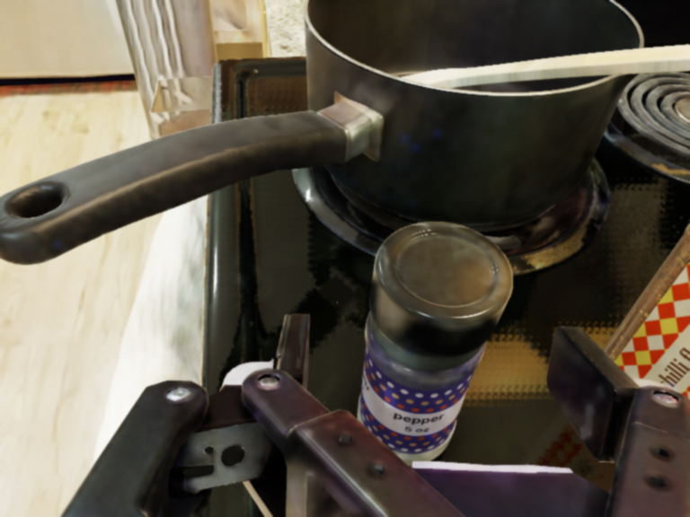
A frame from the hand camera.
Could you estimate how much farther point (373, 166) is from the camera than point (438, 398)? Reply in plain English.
By about 5 in.
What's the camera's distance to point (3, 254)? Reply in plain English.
The camera is 7 in from point (3, 254).
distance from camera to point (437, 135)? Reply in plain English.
Estimated at 11 in.
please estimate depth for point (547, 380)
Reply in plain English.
Approximately 7 in.
